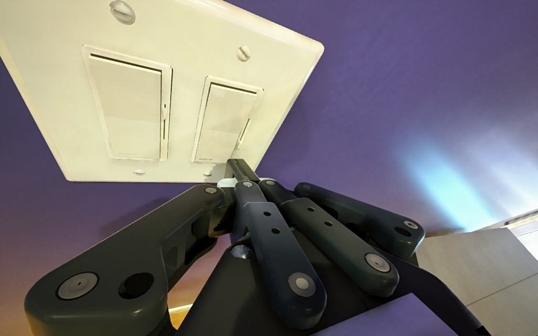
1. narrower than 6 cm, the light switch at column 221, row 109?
yes
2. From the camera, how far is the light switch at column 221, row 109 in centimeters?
approximately 11.1 cm
